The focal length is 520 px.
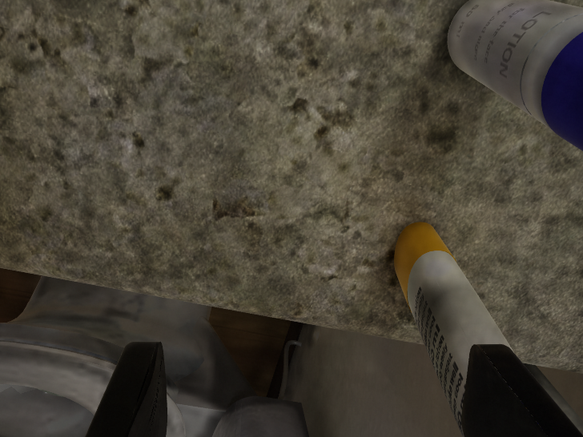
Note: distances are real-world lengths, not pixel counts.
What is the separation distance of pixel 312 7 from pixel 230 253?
0.127 meters

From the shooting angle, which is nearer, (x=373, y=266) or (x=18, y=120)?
(x=18, y=120)

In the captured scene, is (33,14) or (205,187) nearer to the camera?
(33,14)

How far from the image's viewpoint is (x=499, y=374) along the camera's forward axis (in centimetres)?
9.6

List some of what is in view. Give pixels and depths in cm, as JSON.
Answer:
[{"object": "small bottle", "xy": [516, 37], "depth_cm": 16.8}]

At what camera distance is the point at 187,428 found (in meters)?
0.978

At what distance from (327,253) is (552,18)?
151mm

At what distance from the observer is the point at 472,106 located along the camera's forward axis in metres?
0.240

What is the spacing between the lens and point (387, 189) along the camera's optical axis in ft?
0.846

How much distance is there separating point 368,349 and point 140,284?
60.2 centimetres

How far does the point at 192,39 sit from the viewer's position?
0.217 meters

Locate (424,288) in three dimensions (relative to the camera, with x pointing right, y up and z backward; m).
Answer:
(0.057, -0.030, -0.228)

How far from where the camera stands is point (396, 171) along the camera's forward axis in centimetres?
25.3

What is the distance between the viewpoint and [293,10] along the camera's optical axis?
21.4 cm

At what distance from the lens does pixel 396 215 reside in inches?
10.44

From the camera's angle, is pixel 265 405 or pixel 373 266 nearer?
pixel 373 266

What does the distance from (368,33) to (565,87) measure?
0.331 ft

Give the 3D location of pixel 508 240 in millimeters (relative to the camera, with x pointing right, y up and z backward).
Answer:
(112, -11, -276)
